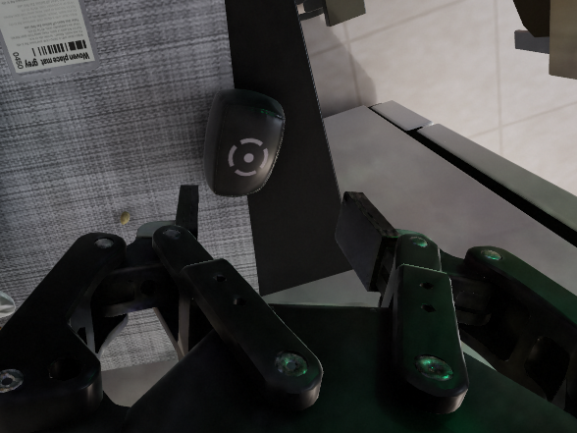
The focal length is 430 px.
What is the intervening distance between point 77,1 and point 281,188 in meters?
0.16

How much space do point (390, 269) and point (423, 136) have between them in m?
0.71

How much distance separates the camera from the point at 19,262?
0.892 ft

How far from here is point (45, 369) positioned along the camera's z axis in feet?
0.23

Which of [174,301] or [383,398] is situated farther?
[174,301]

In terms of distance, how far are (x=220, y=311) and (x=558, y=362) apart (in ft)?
0.29

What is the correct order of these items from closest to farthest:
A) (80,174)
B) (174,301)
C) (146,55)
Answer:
(174,301), (146,55), (80,174)

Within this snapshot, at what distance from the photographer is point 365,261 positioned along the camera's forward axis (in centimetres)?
15.2

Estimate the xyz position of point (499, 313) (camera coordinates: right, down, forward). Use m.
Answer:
(0.060, 0.029, 0.140)

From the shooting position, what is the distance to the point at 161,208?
27.5cm

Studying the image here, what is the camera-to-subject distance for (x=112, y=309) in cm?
11.1

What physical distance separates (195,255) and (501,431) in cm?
7.1

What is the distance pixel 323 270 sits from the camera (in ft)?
1.06

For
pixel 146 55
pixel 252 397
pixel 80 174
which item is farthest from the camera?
pixel 80 174

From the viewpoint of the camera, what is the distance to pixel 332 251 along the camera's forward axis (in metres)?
0.32

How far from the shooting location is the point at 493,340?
135mm

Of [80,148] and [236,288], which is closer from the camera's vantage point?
[236,288]

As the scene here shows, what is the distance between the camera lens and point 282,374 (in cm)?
7.3

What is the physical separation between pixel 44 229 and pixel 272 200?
15.5 cm

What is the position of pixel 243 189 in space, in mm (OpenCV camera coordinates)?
(-26, -14, 235)

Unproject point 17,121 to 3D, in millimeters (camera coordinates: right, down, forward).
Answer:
(-161, -57, 231)
